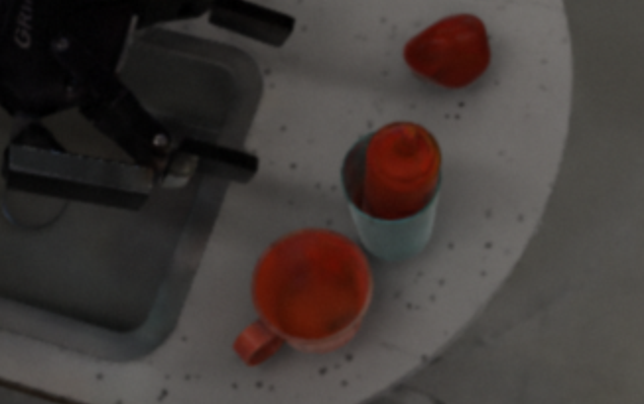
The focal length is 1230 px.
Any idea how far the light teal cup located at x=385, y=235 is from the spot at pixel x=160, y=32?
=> 20cm.
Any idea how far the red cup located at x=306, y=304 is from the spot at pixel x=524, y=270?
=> 63cm.
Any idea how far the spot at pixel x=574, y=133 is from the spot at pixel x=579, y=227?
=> 11cm.
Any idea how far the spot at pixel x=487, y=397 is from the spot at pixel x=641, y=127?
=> 33cm.
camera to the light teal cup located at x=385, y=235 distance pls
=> 59cm.
